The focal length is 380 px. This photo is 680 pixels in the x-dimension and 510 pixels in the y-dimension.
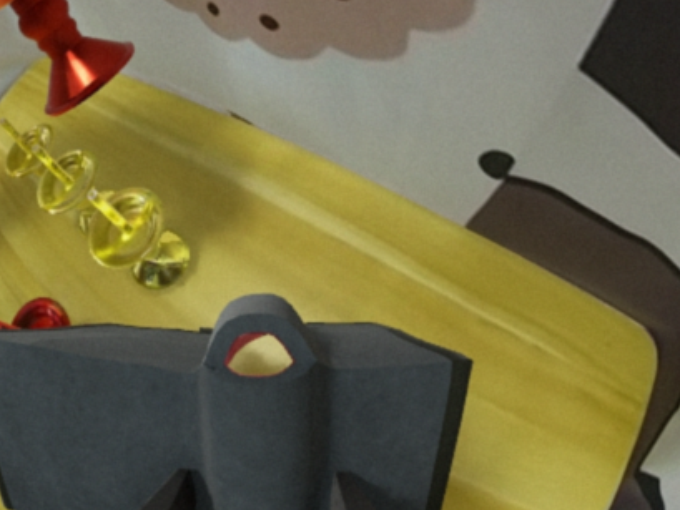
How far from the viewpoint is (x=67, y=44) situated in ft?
0.451

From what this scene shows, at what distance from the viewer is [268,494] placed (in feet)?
0.219

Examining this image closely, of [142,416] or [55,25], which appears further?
[55,25]

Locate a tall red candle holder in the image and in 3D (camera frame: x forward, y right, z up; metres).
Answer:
(70, 77), at (0.143, -0.133, 0.088)

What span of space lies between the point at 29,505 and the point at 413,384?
4.91 inches

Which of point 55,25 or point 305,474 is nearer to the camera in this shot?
point 305,474

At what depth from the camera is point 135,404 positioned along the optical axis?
78 millimetres

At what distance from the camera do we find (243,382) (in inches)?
2.65

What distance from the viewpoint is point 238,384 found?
0.218 ft

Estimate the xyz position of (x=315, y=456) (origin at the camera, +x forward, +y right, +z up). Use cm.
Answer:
(7.8, -0.4, -4.5)

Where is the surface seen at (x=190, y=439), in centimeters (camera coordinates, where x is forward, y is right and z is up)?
(8.2, -3.5, -4.6)

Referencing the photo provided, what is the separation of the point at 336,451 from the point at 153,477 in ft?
0.158

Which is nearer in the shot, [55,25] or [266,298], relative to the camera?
[266,298]

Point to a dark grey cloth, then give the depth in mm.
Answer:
[118,384], 76 mm

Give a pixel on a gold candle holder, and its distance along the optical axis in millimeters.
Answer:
(133, 220), 280 millimeters

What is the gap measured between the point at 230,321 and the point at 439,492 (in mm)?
76

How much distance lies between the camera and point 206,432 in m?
0.073

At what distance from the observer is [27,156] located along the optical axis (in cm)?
30.4

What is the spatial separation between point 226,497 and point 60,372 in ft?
0.161

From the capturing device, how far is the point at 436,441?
0.293 feet
